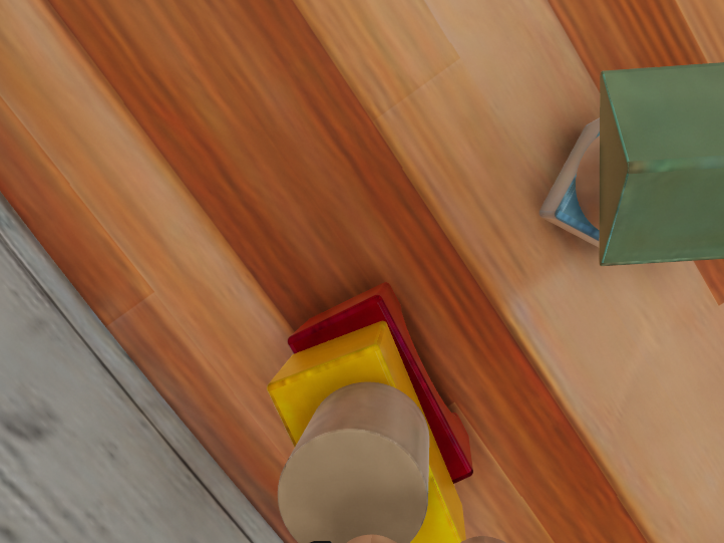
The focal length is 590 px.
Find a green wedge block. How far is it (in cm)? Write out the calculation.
Pixel: (710, 184)
Edges: (686, 65), (698, 259)
Size in pixels = √((698 − 686)² + (259 − 65)²) = 194 px
True size ≈ 3.9 cm
Distance from the camera = focal length × true size ÷ size in pixels = 590 × 3.9 ÷ 194 = 11.9 cm
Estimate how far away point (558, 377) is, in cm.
19.8
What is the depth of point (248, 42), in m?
0.173
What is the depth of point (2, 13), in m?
0.170
